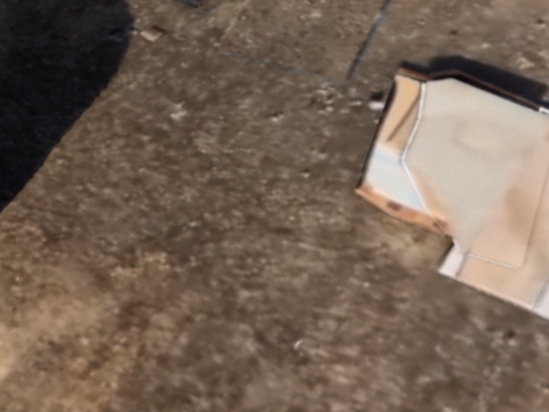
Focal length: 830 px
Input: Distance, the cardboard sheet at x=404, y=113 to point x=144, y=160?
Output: 15.1 in.
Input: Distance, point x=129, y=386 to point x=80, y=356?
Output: 3.1 in.
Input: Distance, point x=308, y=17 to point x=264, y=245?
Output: 17.0 in.
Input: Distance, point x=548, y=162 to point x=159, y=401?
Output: 23.8 in.
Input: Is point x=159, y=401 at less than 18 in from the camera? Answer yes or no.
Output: No.
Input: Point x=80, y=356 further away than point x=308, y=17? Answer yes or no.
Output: No.
